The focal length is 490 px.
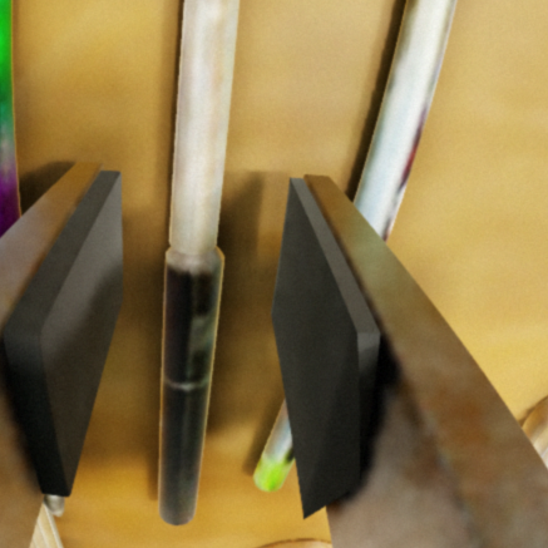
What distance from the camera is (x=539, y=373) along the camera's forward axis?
127 mm

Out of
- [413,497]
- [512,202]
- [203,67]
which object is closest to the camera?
[413,497]

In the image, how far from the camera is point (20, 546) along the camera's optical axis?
0.037 meters

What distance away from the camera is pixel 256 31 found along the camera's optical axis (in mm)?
76

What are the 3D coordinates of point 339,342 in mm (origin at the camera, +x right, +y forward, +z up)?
(6, 44, -6)

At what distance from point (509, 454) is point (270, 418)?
0.317 feet

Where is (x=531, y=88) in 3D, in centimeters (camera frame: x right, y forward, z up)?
(5.3, 8.6, 3.6)

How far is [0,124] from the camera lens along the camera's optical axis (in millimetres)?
66

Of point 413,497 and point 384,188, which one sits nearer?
point 413,497

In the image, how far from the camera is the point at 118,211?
0.227 feet

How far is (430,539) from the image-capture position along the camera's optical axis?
0.091ft

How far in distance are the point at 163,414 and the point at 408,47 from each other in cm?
8.8

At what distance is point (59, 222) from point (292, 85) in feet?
0.163

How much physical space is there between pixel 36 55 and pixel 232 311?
0.064 m

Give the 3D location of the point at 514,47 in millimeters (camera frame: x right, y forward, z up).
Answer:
(49, 82, 42)

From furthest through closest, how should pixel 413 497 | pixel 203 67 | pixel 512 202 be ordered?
pixel 512 202, pixel 203 67, pixel 413 497

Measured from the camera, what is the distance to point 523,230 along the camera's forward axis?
10.2 cm

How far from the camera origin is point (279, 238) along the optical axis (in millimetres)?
96

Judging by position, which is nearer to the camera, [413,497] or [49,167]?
[413,497]

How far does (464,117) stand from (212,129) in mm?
49

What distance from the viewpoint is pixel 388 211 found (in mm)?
86
